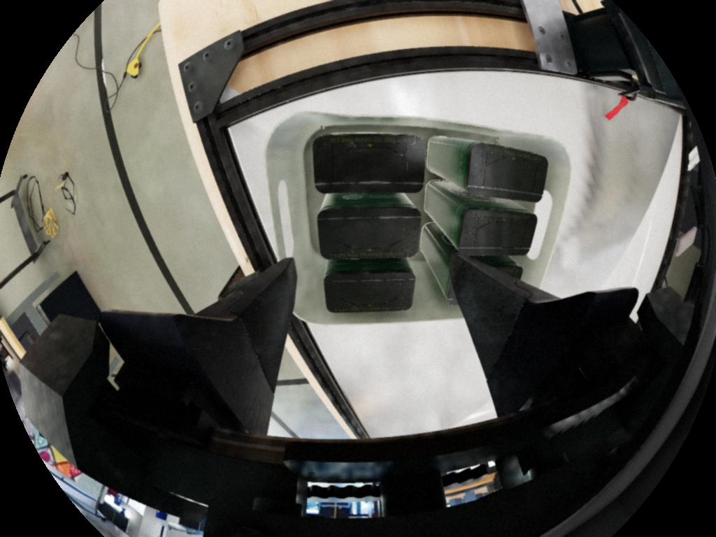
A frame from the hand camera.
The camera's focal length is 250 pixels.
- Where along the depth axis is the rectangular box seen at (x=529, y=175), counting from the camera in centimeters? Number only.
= 12.2
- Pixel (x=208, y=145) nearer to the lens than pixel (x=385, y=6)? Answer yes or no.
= no
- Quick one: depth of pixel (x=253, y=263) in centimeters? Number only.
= 22.4
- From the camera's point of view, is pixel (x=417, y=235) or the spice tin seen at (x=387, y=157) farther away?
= pixel (x=417, y=235)
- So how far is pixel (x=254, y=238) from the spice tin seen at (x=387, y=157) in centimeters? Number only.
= 14.4
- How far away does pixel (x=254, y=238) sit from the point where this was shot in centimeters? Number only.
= 21.2
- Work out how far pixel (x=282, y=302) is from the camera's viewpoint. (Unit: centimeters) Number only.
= 8.9
